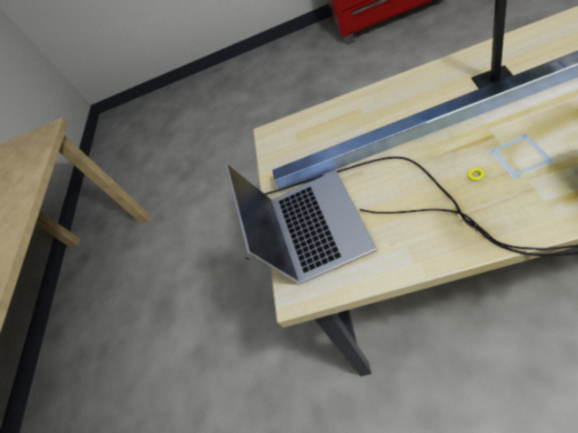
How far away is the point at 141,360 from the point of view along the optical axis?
2016 millimetres

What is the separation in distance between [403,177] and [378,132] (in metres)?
0.157

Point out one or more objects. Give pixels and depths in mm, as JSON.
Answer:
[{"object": "laptop", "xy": [338, 234], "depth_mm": 1061}]

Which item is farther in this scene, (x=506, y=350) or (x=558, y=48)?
(x=506, y=350)

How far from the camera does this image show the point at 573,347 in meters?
1.435

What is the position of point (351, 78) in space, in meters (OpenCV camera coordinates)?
(0.421, -0.929, 2.698)

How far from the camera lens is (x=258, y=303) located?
77.58 inches

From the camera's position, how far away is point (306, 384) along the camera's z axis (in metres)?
1.676

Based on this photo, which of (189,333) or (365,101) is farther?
(189,333)

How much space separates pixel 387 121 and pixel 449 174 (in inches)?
11.22

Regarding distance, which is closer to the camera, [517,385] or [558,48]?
[558,48]

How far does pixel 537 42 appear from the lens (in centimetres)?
121.8

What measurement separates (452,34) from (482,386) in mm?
2150

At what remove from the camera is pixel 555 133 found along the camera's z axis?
102.3 centimetres

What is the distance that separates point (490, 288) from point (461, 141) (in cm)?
81.0

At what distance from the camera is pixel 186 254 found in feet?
7.581

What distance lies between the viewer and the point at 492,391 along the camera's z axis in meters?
1.442

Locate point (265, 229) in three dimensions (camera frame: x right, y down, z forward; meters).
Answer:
(-0.061, 0.033, 1.023)
